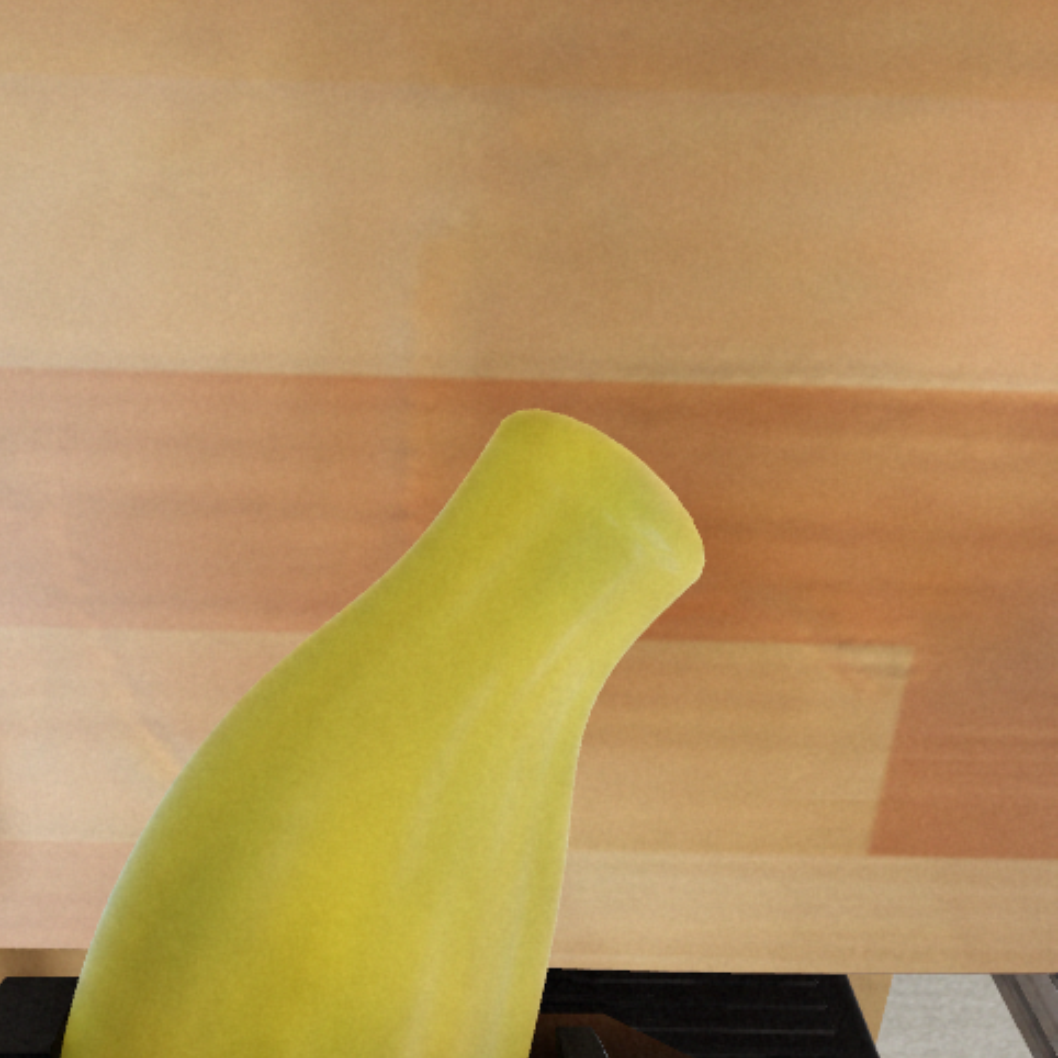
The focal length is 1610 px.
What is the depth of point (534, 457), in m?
0.085
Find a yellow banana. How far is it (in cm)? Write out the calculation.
Location: (363, 966)
Endpoints: (147, 824), (555, 932)
Apparent size = √((555 − 147)² + (932 − 824)²) = 422 px
Real size ≈ 2.5 cm
Depth = focal length × real size ÷ apparent size = 1610 × 2.5 ÷ 422 = 9.5 cm
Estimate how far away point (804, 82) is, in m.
0.151
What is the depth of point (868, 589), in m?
0.178
